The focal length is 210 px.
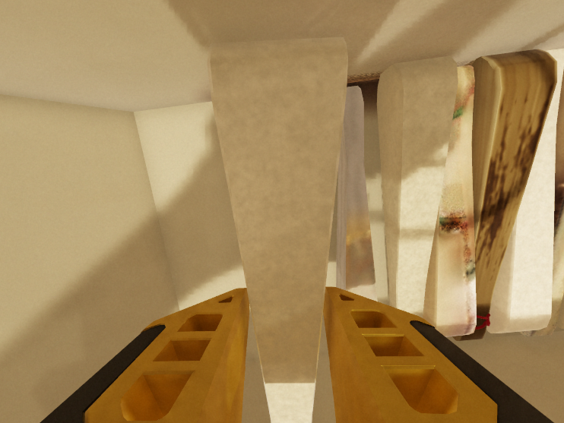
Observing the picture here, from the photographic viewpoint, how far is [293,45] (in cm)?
5.9

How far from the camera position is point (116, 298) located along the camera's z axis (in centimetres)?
12.2

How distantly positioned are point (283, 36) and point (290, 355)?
0.117 m

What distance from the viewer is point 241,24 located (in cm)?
6.0

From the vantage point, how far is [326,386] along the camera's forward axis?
14.3 cm

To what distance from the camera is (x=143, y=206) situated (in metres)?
0.135

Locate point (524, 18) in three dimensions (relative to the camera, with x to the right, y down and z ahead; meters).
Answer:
(0.088, -0.070, 0.076)

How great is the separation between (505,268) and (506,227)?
0.029 meters

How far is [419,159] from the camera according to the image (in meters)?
0.111

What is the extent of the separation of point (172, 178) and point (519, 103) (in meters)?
0.198

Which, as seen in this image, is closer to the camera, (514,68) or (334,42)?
(334,42)

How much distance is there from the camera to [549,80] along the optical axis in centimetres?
10.2

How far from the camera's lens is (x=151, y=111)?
129mm

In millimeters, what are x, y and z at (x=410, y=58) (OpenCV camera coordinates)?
(62, -74, 101)

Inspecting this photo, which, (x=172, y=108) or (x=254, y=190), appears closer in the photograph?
(x=254, y=190)

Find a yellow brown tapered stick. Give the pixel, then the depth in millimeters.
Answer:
(519, 111), 106 millimeters

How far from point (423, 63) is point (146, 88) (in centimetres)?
13.4

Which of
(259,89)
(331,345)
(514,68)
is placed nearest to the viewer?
(259,89)
